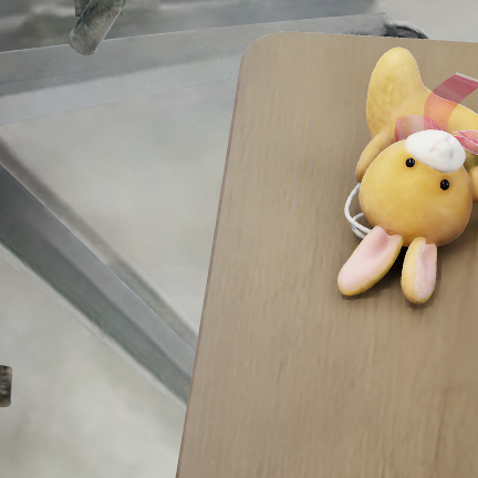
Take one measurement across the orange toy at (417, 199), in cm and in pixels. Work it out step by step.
Real size ≈ 6.8 cm
Opposite edges: (387, 273), (468, 76)
Size in pixels = √((468 - 387)² + (273 - 76)²) = 213 px
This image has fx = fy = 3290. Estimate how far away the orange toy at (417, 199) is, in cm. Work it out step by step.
Depth = focal length · real size / size in pixels = 3290 · 6.8 / 213 = 105.0 cm
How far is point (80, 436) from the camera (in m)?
2.003
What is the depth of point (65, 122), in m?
2.227
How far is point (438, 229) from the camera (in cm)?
105.6
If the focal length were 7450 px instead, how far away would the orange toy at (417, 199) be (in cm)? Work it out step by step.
Depth = focal length · real size / size in pixels = 7450 · 6.8 / 213 = 237.8 cm
